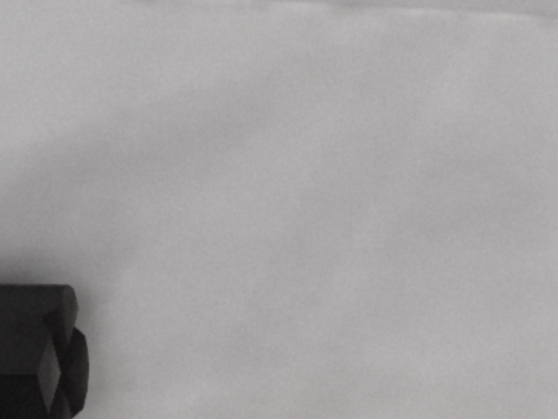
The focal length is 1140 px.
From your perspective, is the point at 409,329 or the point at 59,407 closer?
the point at 59,407

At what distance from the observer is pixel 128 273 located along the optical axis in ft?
0.489

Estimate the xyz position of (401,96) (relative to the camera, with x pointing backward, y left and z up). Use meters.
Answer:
(-0.148, -0.016, 0.015)

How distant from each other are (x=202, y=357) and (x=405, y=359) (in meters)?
0.035

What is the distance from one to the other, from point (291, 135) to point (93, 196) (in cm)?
2.6

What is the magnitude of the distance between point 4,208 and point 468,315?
0.077m

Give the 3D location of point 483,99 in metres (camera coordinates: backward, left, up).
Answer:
(-0.154, -0.028, 0.015)

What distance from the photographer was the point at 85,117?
0.438ft

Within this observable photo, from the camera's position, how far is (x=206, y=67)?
0.135 m

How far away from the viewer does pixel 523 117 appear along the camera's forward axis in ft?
0.519

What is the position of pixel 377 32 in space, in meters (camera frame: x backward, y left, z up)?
(-0.141, -0.012, 0.022)

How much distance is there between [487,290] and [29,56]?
8.3 centimetres

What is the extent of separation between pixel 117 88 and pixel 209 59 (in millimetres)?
11

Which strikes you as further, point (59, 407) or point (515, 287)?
point (515, 287)

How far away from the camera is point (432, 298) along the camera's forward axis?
0.173 m

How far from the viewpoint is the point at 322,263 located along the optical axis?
6.31 inches

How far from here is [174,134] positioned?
139mm

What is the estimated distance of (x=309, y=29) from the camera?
138mm

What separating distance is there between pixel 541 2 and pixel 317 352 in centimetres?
6.0

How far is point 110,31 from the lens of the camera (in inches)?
5.06

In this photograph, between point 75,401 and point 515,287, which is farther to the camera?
point 515,287
